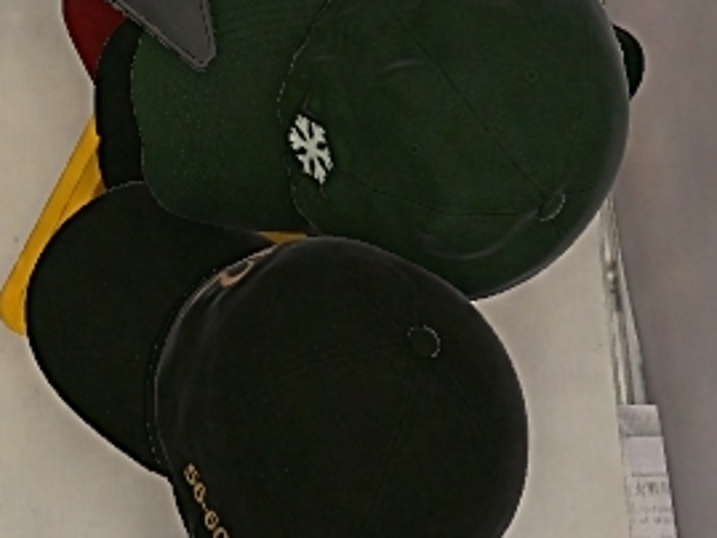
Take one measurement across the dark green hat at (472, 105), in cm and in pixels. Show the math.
Physical size ≈ 20.1 cm
Edge pixels: (213, 32), (625, 149)
Size in the image = sqrt((625 - 213)^2 + (149 - 32)^2) = 428 px
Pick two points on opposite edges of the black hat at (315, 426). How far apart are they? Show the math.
Physical size ≈ 27.2 cm
Edge pixels: (29, 283), (511, 524)
Size in the image = sqrt((511 - 29)^2 + (524 - 283)^2) = 539 px
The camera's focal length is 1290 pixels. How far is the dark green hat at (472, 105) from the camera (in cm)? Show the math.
Depth = focal length * physical size / size in the image = 1290 * 20.1 / 428 = 60.6 cm
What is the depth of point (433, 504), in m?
0.551
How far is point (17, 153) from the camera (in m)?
0.873
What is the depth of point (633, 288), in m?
0.917
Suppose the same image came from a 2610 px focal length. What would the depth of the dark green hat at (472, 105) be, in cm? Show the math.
Depth = focal length * physical size / size in the image = 2610 * 20.1 / 428 = 122.6 cm
